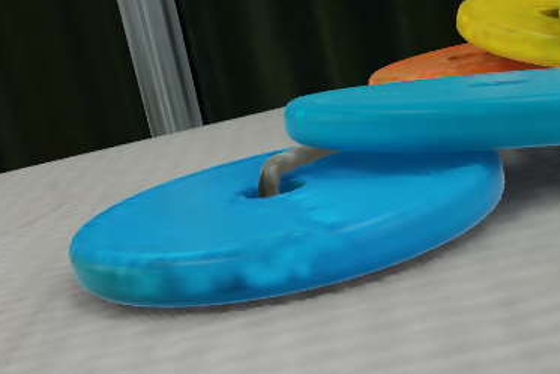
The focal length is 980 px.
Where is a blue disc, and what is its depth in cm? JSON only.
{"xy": [403, 212], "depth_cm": 20.2}
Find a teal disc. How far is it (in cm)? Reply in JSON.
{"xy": [340, 120], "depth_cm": 24.2}
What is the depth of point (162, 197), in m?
0.28
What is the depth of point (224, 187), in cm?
26.9
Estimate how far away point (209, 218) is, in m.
0.24
